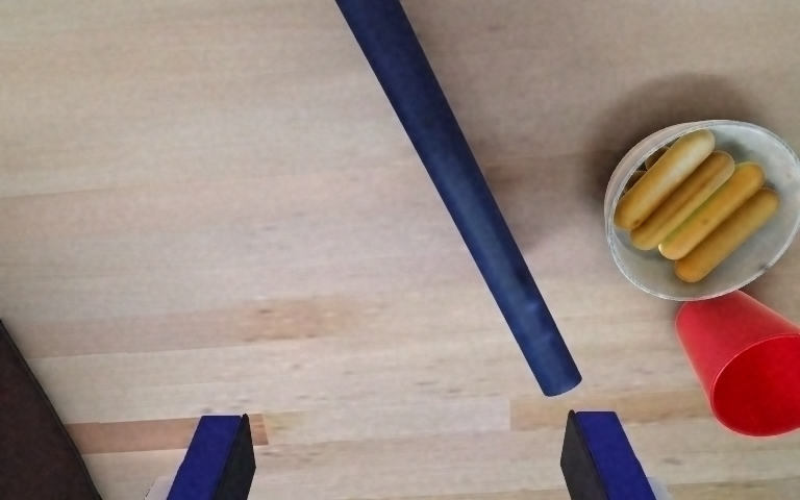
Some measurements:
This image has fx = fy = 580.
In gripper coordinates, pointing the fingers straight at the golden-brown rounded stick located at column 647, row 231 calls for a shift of 14.9 centimeters right and 3.5 centimeters down.
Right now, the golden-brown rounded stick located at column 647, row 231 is 25.8 centimeters from the gripper tips.
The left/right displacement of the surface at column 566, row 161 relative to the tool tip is 10.7 centimeters right.
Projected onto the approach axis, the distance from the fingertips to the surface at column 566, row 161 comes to 25.2 centimeters.
